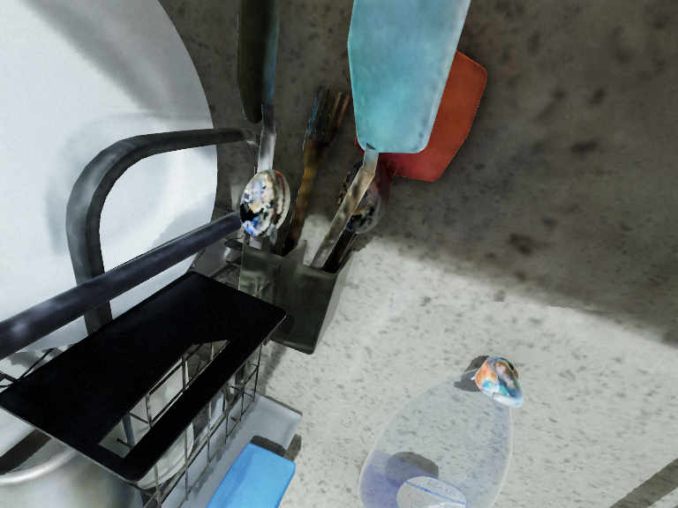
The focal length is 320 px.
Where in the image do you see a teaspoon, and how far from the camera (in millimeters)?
[263,194], 225 millimeters

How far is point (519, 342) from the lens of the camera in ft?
0.948

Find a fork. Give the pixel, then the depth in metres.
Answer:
(310,161), 0.253 metres

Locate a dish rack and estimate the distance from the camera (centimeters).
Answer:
[117,371], 15.0 centimeters

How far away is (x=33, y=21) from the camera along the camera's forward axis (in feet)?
0.512

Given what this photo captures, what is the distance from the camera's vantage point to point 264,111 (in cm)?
20.6

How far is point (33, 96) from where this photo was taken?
6.25 inches

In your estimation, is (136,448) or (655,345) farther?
(655,345)

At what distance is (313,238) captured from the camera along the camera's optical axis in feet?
1.015

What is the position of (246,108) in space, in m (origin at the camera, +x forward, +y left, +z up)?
(0.208, 0.061, 0.097)

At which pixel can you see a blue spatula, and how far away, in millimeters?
(397, 106), 148 millimeters

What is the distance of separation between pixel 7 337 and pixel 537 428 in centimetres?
41.3

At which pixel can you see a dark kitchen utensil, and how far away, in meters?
(250,69), 0.198 meters

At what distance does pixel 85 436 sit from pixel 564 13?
328 mm

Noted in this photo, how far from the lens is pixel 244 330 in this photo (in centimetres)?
19.0

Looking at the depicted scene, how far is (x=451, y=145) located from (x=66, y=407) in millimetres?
254

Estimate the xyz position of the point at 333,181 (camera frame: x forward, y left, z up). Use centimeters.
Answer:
(27.9, 0.5, 6.4)

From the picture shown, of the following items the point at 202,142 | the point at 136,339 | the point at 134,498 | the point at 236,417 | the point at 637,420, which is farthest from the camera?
the point at 236,417

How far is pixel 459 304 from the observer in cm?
29.1

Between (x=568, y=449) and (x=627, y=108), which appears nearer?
(x=627, y=108)

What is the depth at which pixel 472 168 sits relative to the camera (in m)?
0.241

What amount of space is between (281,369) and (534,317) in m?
0.292
